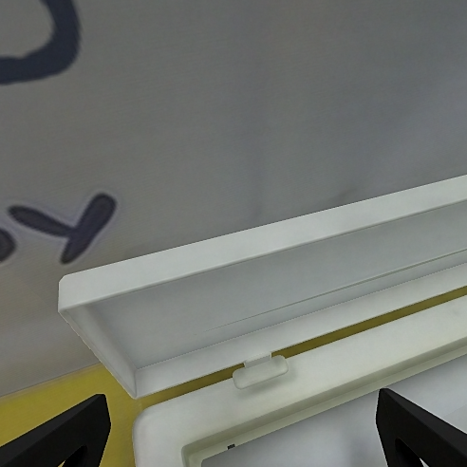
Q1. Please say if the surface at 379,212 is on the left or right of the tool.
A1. right

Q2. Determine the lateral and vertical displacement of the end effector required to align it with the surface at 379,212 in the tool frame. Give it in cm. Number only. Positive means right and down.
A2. 4.6, -6.0

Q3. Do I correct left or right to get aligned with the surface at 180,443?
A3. left

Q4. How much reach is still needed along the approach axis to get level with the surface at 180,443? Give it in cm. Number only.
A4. 2.0

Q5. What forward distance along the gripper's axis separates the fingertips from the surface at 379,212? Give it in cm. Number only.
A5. 2.4

